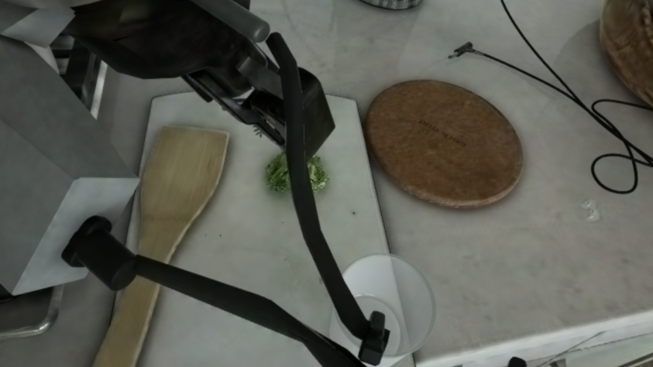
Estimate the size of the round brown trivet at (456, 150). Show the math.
True size ≈ 18.1 cm
Edges: (368, 106), (518, 181)
Size in the image = √((518 − 368)² + (181 − 106)²) = 168 px
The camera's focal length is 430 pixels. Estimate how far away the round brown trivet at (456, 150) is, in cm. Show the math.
Depth = focal length × true size ÷ size in the image = 430 × 18.1 ÷ 168 = 46.3 cm
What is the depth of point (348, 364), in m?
0.109
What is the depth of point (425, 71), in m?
0.568
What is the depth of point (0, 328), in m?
0.292
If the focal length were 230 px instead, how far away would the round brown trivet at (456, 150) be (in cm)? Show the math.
Depth = focal length × true size ÷ size in the image = 230 × 18.1 ÷ 168 = 24.8 cm
